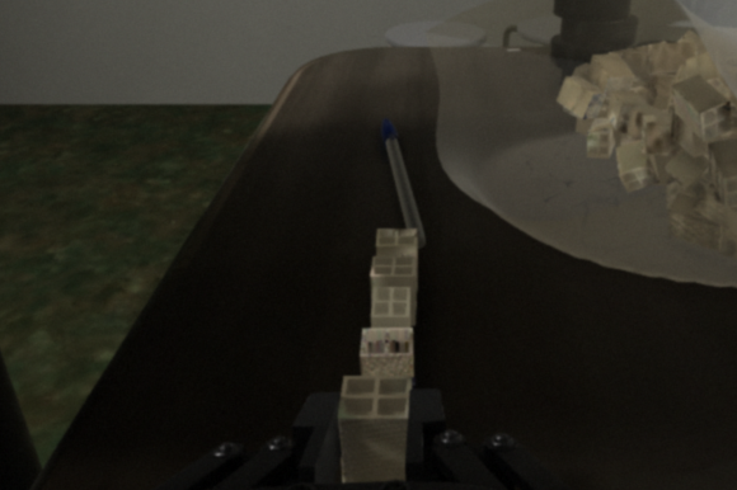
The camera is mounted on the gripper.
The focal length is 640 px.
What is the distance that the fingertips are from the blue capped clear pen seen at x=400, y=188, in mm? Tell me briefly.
Close to 196 mm.
